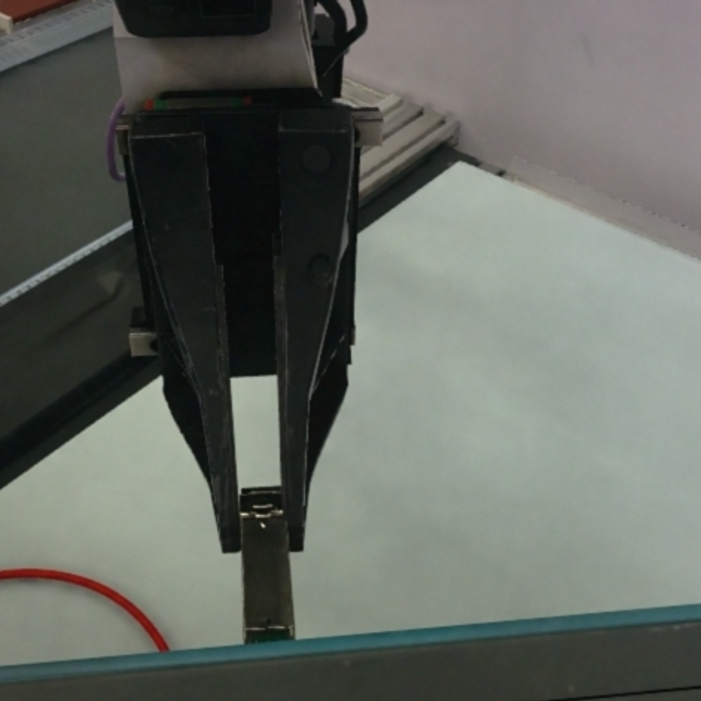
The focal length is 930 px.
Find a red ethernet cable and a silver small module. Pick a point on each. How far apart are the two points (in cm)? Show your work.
Red ethernet cable: pixel (85, 584), depth: about 56.7 cm
Silver small module: pixel (267, 572), depth: about 24.9 cm
Offset in the image plane: about 15.4 cm
Depth offset = 56.7 - 24.9 = 31.8 cm
Straight-line distance = sqrt(offset in the image plane^2 + depth offset^2) = sqrt(15.4^2 + 31.8^2) = 35.3 cm
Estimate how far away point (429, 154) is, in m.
1.005
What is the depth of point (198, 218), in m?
0.267
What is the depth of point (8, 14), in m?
1.094
